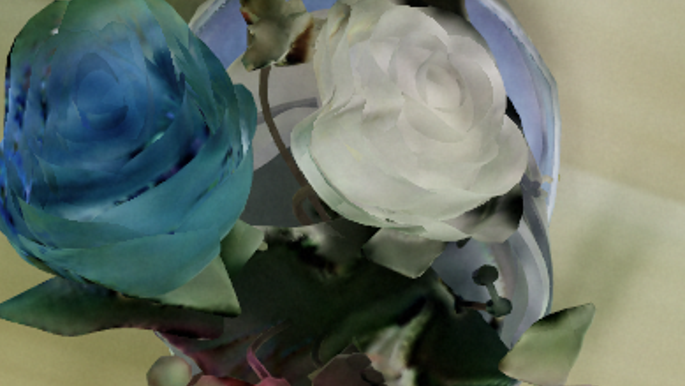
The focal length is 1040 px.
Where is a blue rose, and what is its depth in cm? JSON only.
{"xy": [69, 180], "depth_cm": 13.0}
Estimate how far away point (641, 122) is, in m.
0.288
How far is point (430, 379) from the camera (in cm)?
21.5
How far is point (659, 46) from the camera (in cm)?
27.5
